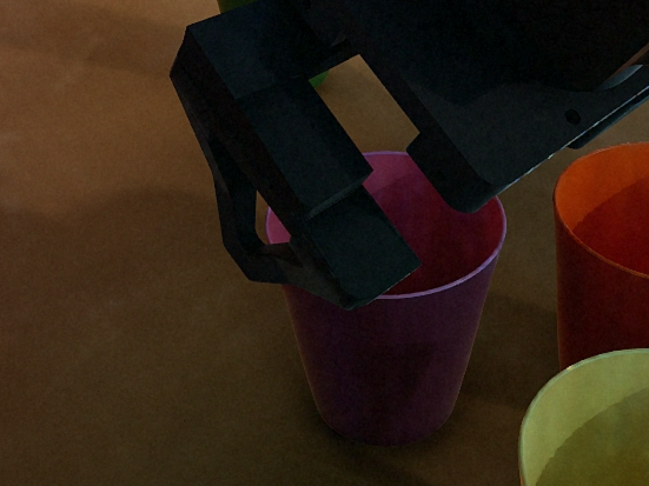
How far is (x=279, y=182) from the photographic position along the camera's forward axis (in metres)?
0.187

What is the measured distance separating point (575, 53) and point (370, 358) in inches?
5.58

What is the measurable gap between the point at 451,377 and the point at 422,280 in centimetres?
4.9

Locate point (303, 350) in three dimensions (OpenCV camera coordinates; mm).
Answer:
(-7, 36, 304)

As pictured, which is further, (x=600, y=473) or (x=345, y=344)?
(x=345, y=344)

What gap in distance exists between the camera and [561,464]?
0.250 meters

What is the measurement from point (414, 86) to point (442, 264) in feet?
0.520

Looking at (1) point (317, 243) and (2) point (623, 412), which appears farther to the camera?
(2) point (623, 412)

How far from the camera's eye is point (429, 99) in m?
0.178

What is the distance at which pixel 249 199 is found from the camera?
23.9 centimetres

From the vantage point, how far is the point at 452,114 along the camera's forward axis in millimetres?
179

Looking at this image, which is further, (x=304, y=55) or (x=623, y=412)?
(x=623, y=412)

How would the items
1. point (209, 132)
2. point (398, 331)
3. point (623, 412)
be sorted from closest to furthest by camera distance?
1. point (209, 132)
2. point (623, 412)
3. point (398, 331)

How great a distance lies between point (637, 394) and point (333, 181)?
11.4 cm

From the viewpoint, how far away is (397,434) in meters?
0.313

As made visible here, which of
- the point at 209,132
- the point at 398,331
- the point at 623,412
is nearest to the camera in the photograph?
the point at 209,132

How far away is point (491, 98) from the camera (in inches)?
7.27

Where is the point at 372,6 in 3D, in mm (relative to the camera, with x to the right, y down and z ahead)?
(10, -47, 183)

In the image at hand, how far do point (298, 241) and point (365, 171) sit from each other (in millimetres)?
21

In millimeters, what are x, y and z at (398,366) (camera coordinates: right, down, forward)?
(23, 38, 284)

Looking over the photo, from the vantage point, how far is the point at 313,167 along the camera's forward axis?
18.9 centimetres

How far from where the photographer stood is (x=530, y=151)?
0.183 metres

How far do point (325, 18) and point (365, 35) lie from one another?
0.037 feet
